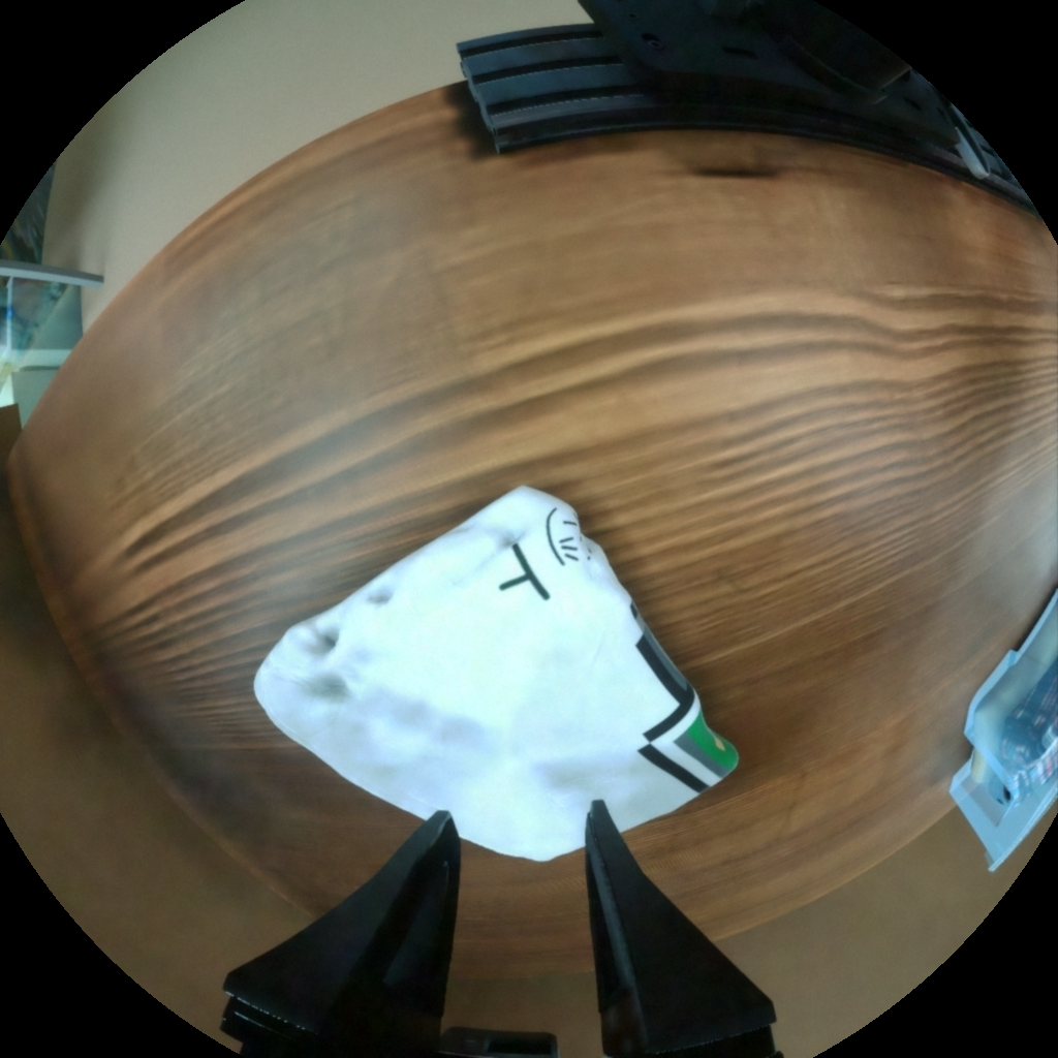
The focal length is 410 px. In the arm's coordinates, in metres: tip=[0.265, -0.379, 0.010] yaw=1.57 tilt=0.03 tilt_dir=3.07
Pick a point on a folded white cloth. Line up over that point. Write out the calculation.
Folded white cloth: pixel (485, 638)
Going straight down, the gripper lands at: (521, 738)
Offset right in the image ≈ -0.011 m
Offset up in the image ≈ 0.043 m
Image right, in the arm's axes = (cos(yaw), sin(yaw)) = (cos(1.57), sin(1.57)) = (0.001, 1.000)
Image up, in the arm's axes = (-sin(yaw), cos(yaw)) = (-1.000, 0.001)
Move = offset right × image right + offset up × image up = -0.011 × (0.001, 1.000) + 0.043 × (-1.000, 0.001) = (-0.043, -0.011) m
Goal = tip + move = (0.265, -0.379) + (-0.043, -0.011) = (0.222, -0.390) m
Distance to move = √((-0.043)² + (-0.011)²) = 0.044 m
Lined up before moving (within 0.02 m)? 0.044 ≥ 0.02, so no
